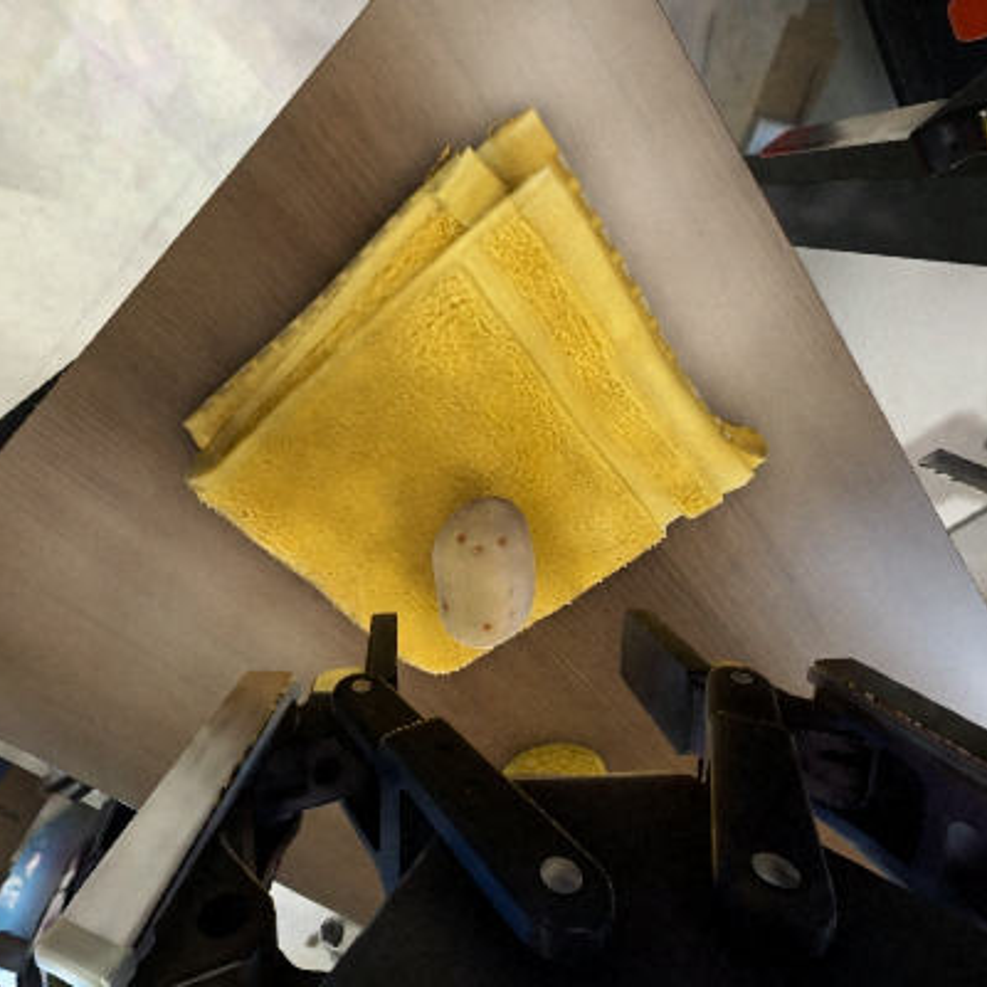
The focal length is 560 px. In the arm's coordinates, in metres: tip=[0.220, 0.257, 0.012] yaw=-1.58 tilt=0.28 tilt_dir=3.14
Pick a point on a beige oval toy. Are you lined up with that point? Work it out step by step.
Beige oval toy: pixel (489, 566)
Spot straight below the gripper: (489, 568)
Error right in the image ≈ 0.000 m
Error up in the image ≈ 0.001 m
Image right, in the arm's axes = (cos(yaw), sin(yaw)) = (cos(-1.58), sin(-1.58)) = (-0.009, -1.000)
Image up, in the arm's axes = (-sin(yaw), cos(yaw)) = (1.000, -0.009)
Move = error right × image right + error up × image up = 0.000 × (-0.009, -1.000) + 0.001 × (1.000, -0.009) = (0.001, 0.000) m
New position = tip + move = (0.220, 0.257) + (0.001, 0.000) = (0.221, 0.257) m
Length of the move = √(0.001² + 0.000²) = 0.001 m
Lined up (within 0.02 m)? 0.001 < 0.02, so yes
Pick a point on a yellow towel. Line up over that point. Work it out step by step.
Yellow towel: pixel (452, 324)
Spot straight below the gripper: (489, 568)
Error right in the image ≈ -0.012 m
Error up in the image ≈ 0.076 m
Image right, in the arm's axes = (cos(yaw), sin(yaw)) = (cos(-1.58), sin(-1.58)) = (-0.009, -1.000)
Image up, in the arm's axes = (-sin(yaw), cos(yaw)) = (1.000, -0.009)
Move = error right × image right + error up × image up = -0.012 × (-0.009, -1.000) + 0.076 × (1.000, -0.009) = (0.076, 0.011) m
New position = tip + move = (0.220, 0.257) + (0.076, 0.011) = (0.296, 0.268) m
Length of the move = √(0.076² + 0.011²) = 0.077 m
Lined up before moving (within 0.02 m)? 0.077 ≥ 0.02, so no
